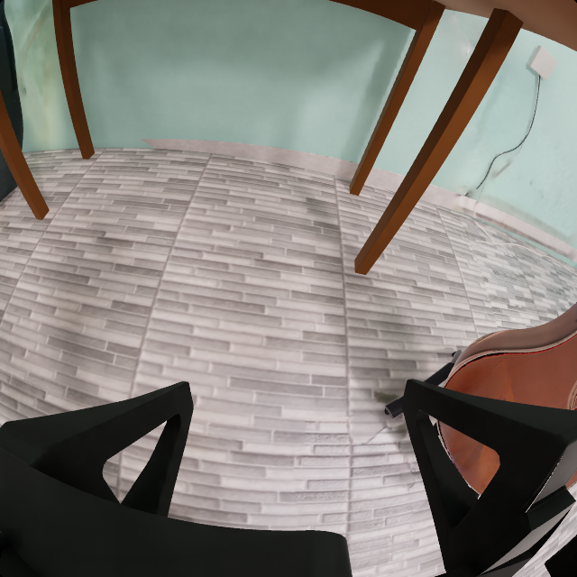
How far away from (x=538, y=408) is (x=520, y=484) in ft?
0.066

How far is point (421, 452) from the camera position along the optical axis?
8.4cm

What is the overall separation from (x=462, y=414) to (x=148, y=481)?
10.2 cm

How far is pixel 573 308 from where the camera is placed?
219 mm

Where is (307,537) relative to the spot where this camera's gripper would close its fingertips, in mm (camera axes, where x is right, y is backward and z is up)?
(-2, 82, 14)

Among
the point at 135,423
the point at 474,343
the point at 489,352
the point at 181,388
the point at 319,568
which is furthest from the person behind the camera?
the point at 474,343

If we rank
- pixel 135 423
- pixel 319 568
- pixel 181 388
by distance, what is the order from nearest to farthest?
pixel 319 568 < pixel 135 423 < pixel 181 388

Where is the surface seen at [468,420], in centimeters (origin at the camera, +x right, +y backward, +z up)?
(5.0, -6.1, -3.7)

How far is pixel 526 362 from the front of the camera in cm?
24.3

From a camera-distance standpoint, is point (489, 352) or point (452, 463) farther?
point (489, 352)

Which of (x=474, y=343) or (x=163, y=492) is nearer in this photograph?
(x=163, y=492)

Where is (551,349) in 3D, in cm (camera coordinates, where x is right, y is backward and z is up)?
(30.4, -21.7, -7.0)

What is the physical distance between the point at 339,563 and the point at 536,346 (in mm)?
364

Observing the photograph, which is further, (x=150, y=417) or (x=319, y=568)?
(x=150, y=417)

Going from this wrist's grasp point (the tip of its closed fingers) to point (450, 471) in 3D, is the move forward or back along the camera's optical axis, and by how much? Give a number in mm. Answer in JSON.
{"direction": "back", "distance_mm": 34}

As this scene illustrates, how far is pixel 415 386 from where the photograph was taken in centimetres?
9.6

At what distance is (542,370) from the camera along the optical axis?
227mm

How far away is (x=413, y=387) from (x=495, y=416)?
47 millimetres

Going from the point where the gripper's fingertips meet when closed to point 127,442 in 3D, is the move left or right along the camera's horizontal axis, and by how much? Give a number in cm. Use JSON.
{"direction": "left", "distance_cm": 4.6}

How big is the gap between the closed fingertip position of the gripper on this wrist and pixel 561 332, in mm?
339

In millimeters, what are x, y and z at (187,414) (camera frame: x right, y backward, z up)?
(-40, -98, -50)

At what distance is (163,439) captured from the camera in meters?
0.085

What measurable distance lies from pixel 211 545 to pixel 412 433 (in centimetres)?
9.5

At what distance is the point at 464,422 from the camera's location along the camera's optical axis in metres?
0.063

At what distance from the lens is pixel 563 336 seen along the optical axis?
0.681ft

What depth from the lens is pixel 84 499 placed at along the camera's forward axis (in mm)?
24
